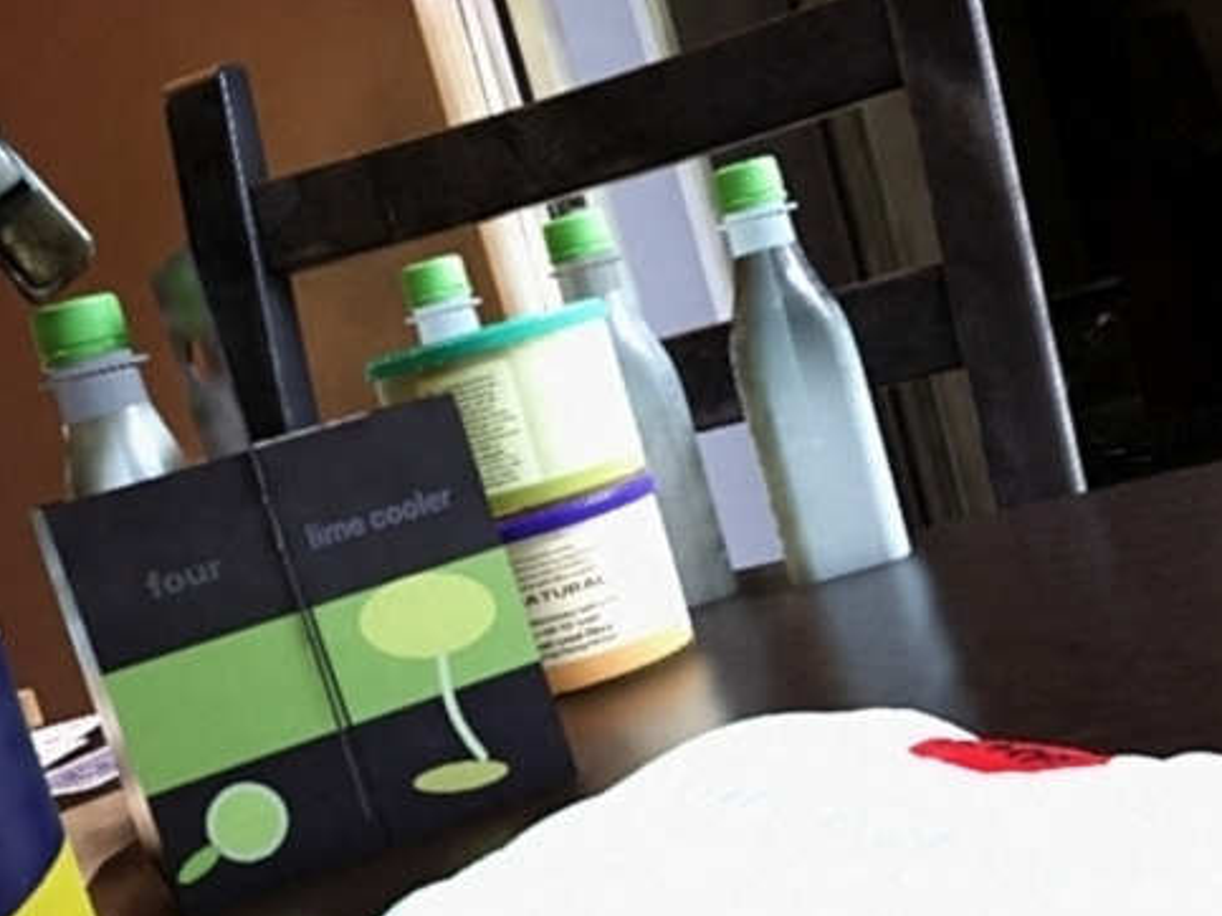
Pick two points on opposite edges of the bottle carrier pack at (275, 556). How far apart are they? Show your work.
Actual span: about 16.6 cm
Opposite edges: (173, 253), (375, 850)
Span in pixels = sqrt((375 - 173)^2 + (850 - 253)^2) = 630 px
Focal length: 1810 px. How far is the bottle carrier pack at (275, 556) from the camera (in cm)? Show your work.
Depth = focal length * actual span / span in pixels = 1810 * 16.6 / 630 = 47.7 cm
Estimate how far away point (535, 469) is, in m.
0.604
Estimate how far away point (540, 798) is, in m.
0.491
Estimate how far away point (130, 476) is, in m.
0.516
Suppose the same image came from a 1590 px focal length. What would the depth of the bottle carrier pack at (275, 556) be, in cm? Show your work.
Depth = focal length * actual span / span in pixels = 1590 * 16.6 / 630 = 41.9 cm
